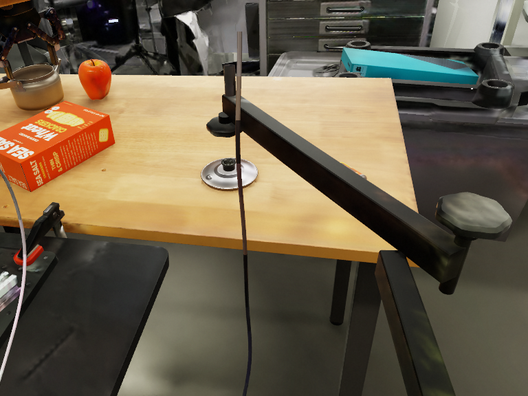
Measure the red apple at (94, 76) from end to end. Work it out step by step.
True size ≈ 9.1 cm
Endpoints: (94, 59), (94, 99)
Size in pixels = 99 − 59 = 40 px
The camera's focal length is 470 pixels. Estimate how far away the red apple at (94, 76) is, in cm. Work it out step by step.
Distance = focal length × true size ÷ size in pixels = 470 × 9.1 ÷ 40 = 106.9 cm
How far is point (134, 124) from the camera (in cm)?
98.0
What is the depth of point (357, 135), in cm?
86.6
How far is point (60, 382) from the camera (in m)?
0.498
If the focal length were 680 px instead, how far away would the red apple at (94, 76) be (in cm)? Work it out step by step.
Distance = focal length × true size ÷ size in pixels = 680 × 9.1 ÷ 40 = 154.7 cm
